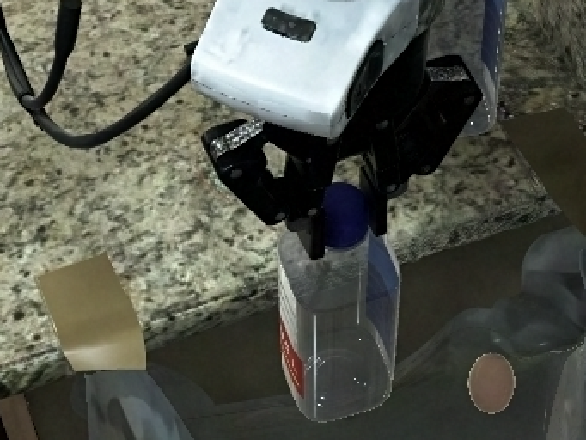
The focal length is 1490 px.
**Question:** Is pixel column 30, row 341 or is pixel column 62, row 64 the farther one from the camera?
**Answer:** pixel column 30, row 341

**Question:** Is the blue capped water bottle at pixel column 334, row 356 or is pixel column 447, row 162 the farther one from the camera?
**Answer:** pixel column 447, row 162

**Question:** Is pixel column 528, row 107 or is pixel column 289, row 373 the farther one from the camera?
**Answer:** pixel column 528, row 107

**Question:** Is pixel column 353, row 189 or is pixel column 315, row 105 the farther one from the camera?
**Answer:** pixel column 353, row 189

